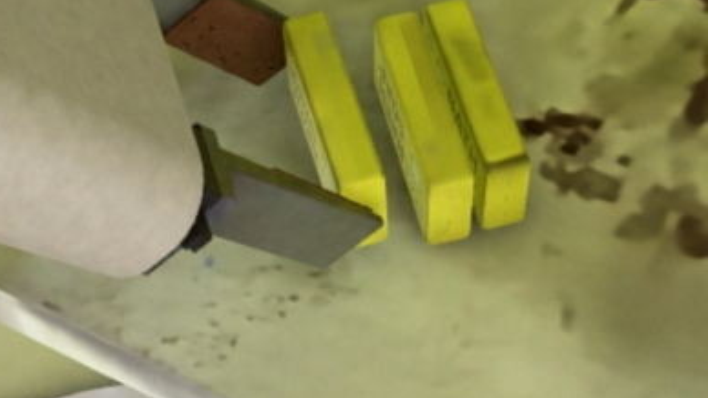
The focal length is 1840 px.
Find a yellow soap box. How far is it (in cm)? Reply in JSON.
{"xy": [336, 154], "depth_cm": 56.4}
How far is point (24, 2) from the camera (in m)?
0.467
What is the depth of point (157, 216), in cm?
47.4
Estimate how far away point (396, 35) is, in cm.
60.7
